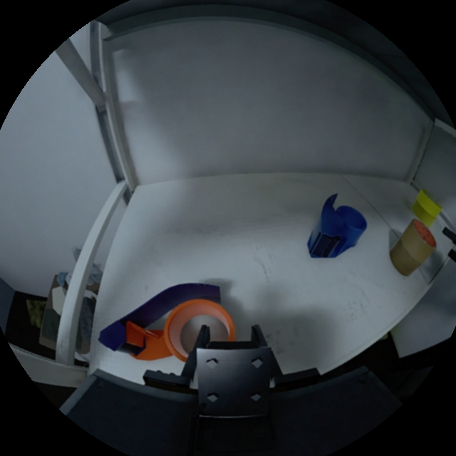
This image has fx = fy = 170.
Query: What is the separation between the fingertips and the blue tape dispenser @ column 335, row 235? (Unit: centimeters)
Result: Roughly 20.5 cm.
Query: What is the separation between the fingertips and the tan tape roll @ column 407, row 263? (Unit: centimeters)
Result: Roughly 37.2 cm.
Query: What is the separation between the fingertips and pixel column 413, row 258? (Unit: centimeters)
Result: Roughly 37.5 cm.
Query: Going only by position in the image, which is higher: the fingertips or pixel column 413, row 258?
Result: Pixel column 413, row 258.
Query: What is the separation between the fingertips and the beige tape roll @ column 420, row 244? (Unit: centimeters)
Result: Roughly 37.1 cm.
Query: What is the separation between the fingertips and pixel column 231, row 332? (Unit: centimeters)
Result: Roughly 1.4 cm.
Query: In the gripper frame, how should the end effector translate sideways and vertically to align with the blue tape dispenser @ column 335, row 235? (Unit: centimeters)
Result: 16.4 cm to the right, then 8.2 cm up.
